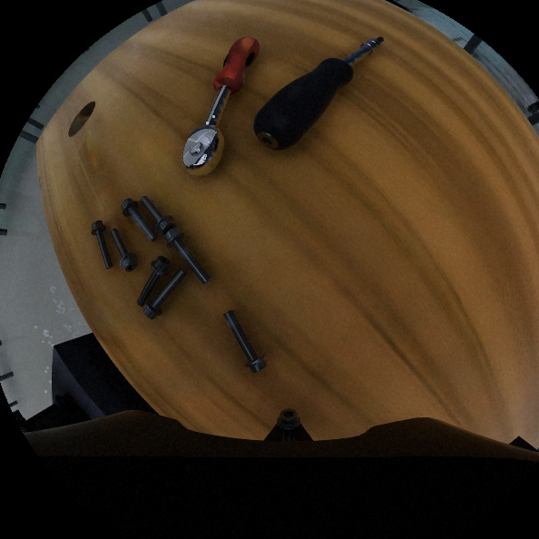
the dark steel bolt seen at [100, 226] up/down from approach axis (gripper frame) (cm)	up by 12.5
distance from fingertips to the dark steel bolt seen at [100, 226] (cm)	18.2
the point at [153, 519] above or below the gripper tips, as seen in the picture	below
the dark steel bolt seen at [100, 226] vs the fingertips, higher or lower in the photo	higher
